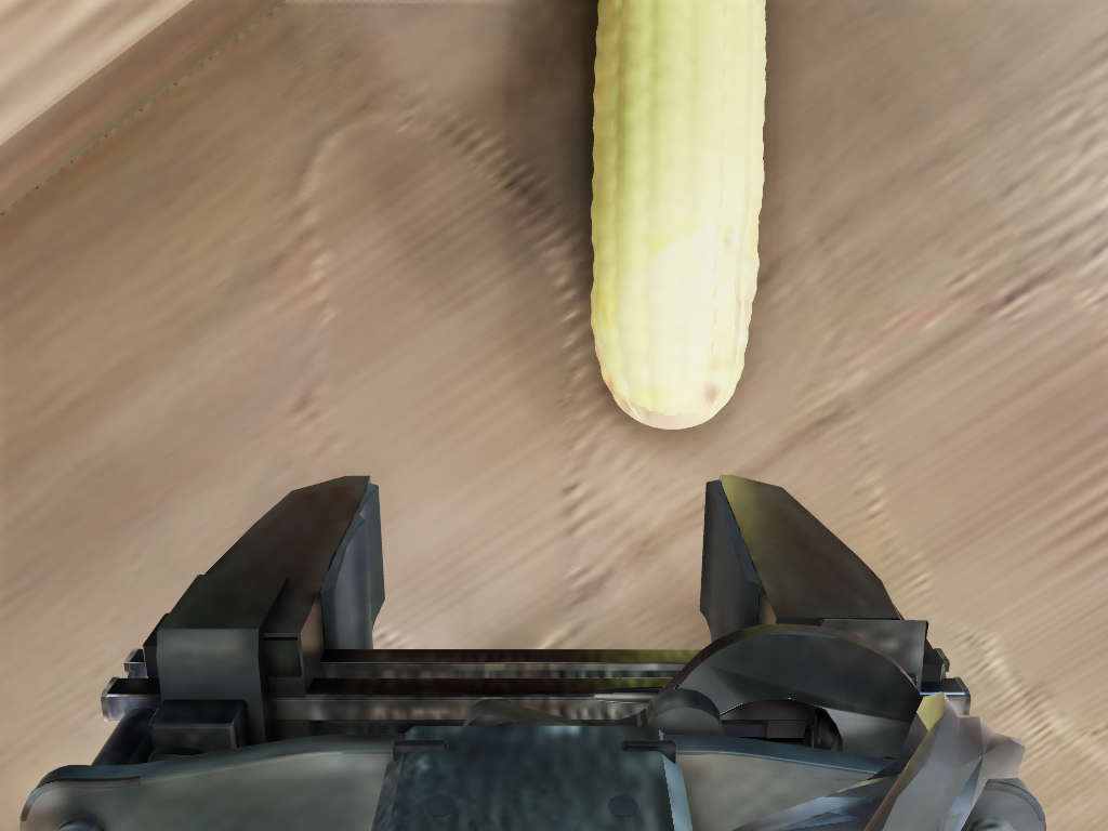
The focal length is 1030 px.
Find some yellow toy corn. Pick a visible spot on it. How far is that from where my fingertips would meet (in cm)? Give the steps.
Where the fingertips would meet: at (543, 542), depth ~ 16.4 cm
Yellow toy corn: at (703, 79), depth ~ 18.8 cm
Forward = object depth - fingertip depth = 18.8 - 16.4 = 2.4 cm
Right of the fingertips ~ 2.9 cm
Down from the fingertips ~ -8.2 cm
Total distance = sqrt(forward**2 + right**2 + down**2) = sqrt(2.4**2 + 2.9**2 + (-8.2)**2) = 9.0 cm
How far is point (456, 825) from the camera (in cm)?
8.8
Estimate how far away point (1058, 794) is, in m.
0.24
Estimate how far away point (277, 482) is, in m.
0.23
